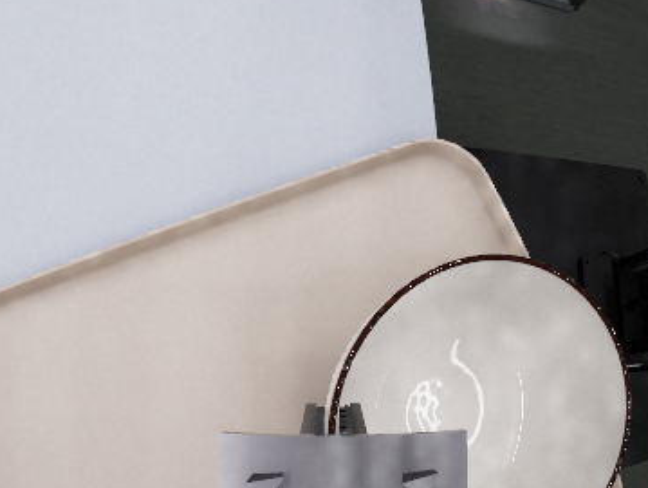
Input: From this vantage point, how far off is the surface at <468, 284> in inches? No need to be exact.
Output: 7 in
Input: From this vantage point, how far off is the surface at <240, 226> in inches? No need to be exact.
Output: 9 in
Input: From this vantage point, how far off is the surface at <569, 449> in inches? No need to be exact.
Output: 7 in
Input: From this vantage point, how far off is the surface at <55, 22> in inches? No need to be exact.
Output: 10 in
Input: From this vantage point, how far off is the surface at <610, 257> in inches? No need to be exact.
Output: 25 in
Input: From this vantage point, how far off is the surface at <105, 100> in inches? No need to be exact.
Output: 10 in
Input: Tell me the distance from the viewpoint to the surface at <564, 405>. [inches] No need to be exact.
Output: 7 in
